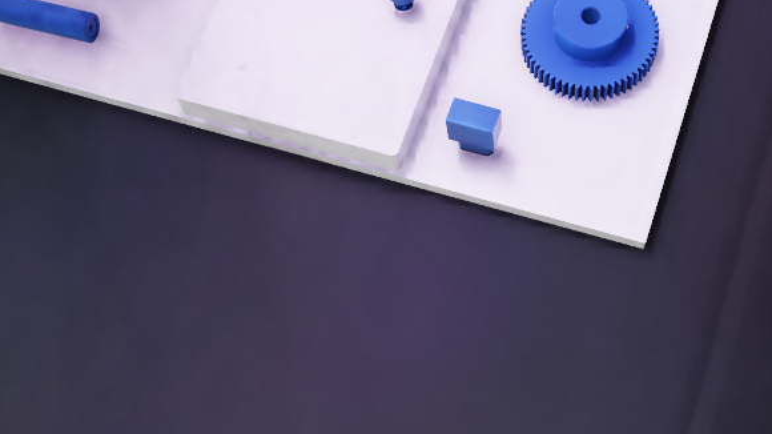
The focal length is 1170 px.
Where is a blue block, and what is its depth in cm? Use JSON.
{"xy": [477, 133], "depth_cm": 49.6}
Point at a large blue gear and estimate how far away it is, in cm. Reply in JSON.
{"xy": [574, 55], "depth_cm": 51.9}
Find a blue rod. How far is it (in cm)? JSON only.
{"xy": [84, 20], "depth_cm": 53.2}
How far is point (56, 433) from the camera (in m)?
0.49
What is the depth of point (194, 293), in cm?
50.6
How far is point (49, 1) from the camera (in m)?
0.55
